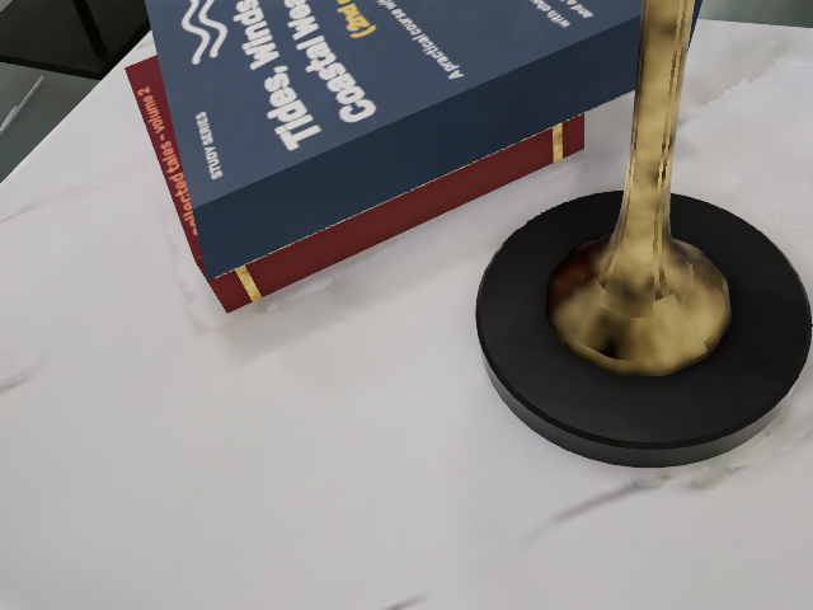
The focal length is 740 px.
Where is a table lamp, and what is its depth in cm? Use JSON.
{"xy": [592, 313], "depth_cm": 29.3}
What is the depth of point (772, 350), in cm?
28.5
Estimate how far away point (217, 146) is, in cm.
32.4
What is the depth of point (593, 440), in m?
0.278
